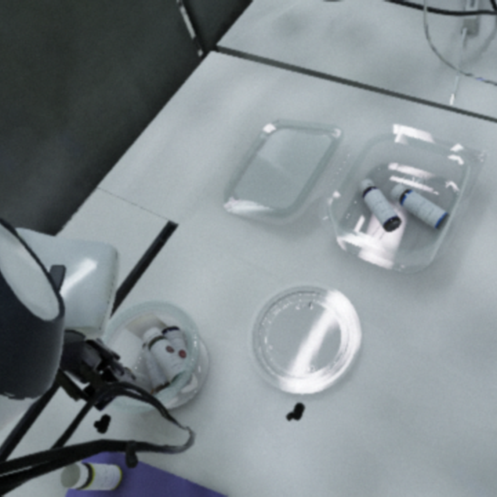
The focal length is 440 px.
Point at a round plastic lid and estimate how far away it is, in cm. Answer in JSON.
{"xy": [314, 352], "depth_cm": 51.3}
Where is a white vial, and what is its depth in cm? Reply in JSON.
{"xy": [373, 202], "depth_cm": 56.9}
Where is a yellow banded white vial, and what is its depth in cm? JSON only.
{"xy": [97, 479], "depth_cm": 44.3}
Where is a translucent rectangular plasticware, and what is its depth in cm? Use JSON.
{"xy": [282, 162], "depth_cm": 63.2}
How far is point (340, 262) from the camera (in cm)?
56.4
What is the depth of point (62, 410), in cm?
53.8
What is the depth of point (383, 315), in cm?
52.2
